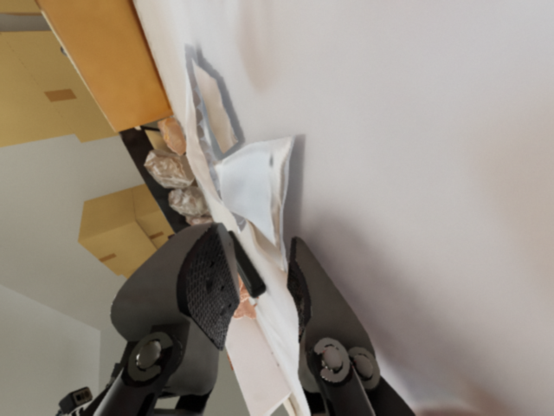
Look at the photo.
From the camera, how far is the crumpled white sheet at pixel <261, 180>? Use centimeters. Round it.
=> 9 centimeters
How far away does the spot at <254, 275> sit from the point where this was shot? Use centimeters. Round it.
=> 23 centimeters
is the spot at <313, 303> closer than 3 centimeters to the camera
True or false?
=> False
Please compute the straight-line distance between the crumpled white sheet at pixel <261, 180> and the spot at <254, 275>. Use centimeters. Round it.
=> 17 centimeters
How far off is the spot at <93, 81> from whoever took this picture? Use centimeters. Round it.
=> 31 centimeters
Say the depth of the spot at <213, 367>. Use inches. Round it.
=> 3 inches
